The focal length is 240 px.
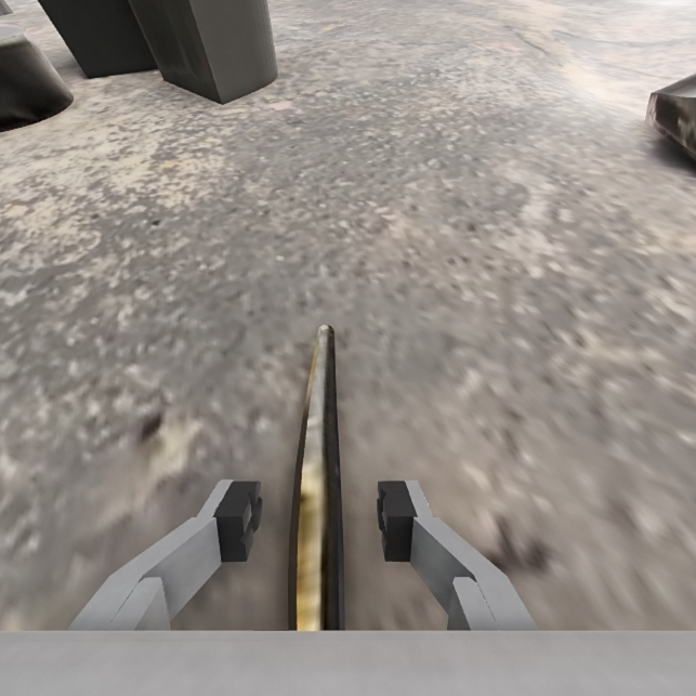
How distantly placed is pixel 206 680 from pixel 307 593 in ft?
0.198

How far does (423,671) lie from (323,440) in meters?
0.076

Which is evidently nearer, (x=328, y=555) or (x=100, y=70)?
(x=328, y=555)

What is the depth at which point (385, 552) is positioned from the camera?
81 mm

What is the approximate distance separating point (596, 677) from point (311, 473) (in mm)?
84

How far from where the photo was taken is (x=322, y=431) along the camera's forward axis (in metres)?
0.114

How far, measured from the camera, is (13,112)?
0.244 metres

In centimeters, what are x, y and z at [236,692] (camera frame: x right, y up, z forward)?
(-1.8, -5.1, 3.7)

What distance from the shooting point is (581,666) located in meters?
0.043

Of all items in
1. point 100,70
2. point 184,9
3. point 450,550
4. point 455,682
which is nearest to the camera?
point 455,682

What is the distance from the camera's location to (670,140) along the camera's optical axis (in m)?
0.289

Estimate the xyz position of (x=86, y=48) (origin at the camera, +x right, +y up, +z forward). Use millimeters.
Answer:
(-376, 423, 298)

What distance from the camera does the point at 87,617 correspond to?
0.161 ft

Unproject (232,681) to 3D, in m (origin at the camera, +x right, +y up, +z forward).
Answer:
(-0.019, -0.051, 0.038)

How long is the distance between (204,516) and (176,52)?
502 mm

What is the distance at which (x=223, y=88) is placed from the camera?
0.929ft

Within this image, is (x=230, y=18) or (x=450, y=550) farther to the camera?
(x=230, y=18)

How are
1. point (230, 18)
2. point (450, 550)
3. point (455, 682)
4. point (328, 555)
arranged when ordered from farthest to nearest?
1. point (230, 18)
2. point (328, 555)
3. point (450, 550)
4. point (455, 682)

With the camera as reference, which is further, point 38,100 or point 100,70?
point 100,70

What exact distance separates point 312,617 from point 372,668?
0.061 m

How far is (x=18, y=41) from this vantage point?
23.0 centimetres

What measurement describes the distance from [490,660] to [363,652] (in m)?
0.021

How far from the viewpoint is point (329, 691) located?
0.038 meters
